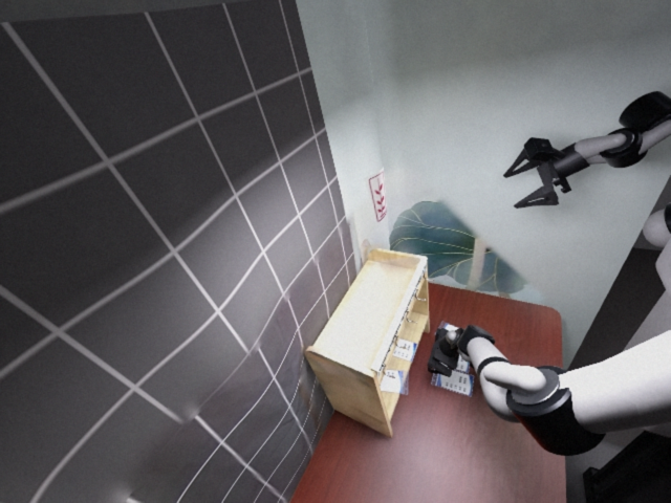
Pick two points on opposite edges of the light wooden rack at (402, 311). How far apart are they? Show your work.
Physical span ≈ 51.4 cm
Edges: (342, 412), (398, 251)
Span in pixels = √((398 - 342)² + (412 - 251)²) = 170 px
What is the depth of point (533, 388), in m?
0.36
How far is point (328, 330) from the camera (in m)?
0.77
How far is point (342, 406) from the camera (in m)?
0.85
